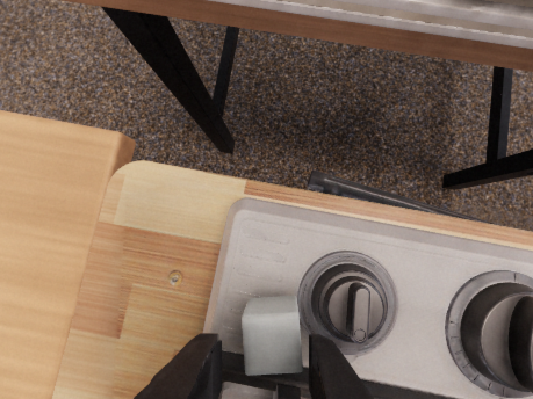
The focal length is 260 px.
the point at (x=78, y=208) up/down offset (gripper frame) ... up: 0.052 m
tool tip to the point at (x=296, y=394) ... 0.027 m
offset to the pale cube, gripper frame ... right: 0.001 m, up: 0.012 m and forward: 0.005 m
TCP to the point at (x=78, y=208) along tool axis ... 0.078 m
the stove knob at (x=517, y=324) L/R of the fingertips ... right
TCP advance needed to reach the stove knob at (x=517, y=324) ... 0.013 m
